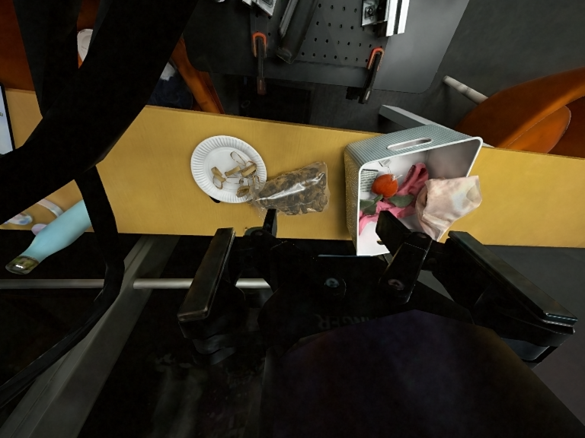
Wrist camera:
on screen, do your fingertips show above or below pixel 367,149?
Below
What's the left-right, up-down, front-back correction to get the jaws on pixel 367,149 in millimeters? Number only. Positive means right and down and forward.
168, -3, 388
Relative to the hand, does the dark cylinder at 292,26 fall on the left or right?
left
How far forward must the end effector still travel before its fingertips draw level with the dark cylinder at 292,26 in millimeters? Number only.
346
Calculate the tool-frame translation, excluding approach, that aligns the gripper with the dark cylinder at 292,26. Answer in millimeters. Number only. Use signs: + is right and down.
-35, -236
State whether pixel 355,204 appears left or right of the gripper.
right
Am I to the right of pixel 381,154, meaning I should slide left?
No
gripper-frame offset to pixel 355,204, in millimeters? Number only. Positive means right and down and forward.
156, 153, 376
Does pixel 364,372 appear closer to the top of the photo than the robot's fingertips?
No
